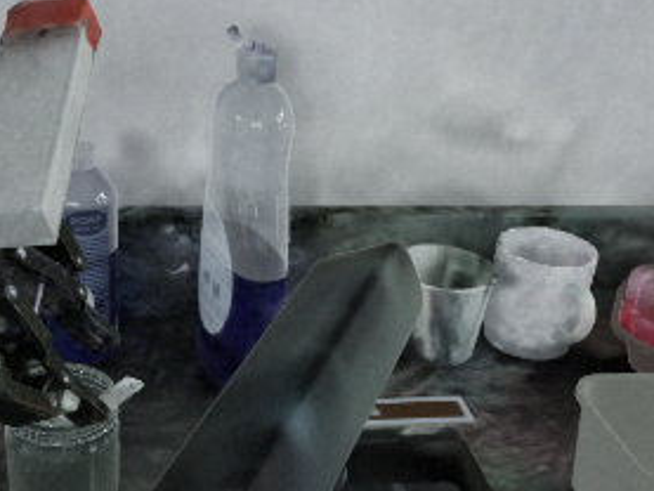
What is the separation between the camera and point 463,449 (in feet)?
2.502

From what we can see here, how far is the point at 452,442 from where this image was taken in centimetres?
76.2

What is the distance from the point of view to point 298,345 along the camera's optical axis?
30.3 cm

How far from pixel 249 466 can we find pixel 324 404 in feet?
0.136

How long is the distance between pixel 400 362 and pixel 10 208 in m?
0.534

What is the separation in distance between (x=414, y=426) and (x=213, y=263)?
7.80 inches

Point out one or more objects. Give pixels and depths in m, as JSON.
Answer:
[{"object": "dish soap bottle", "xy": [223, 345], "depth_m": 0.764}, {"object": "white mug", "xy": [548, 272], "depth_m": 0.839}]

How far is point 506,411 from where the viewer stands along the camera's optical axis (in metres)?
0.805

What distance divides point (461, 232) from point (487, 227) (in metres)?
0.023

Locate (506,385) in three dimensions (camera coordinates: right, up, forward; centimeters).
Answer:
(14.5, -11.6, 83.9)

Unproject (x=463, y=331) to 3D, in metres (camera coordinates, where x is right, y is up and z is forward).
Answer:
(0.111, -0.071, 0.837)

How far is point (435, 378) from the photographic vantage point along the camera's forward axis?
837 mm

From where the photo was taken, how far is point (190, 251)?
0.857m

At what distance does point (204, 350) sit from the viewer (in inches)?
31.32

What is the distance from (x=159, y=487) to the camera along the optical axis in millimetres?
254
